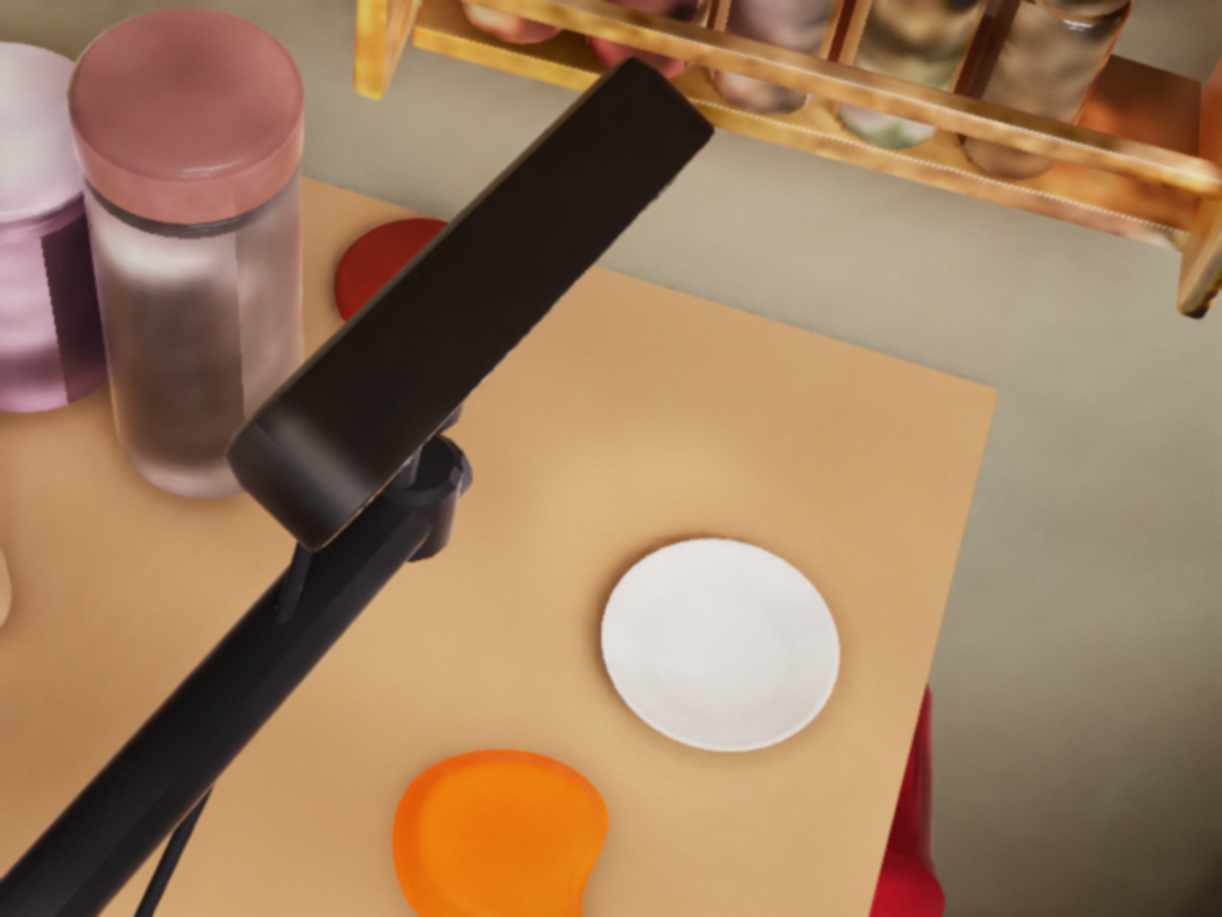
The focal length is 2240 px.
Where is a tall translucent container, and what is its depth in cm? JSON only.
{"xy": [179, 247], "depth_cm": 76.3}
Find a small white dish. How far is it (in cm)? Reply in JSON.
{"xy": [696, 651], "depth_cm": 88.5}
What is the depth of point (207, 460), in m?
0.874
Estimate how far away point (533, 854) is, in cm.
82.2
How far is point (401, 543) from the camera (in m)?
0.628
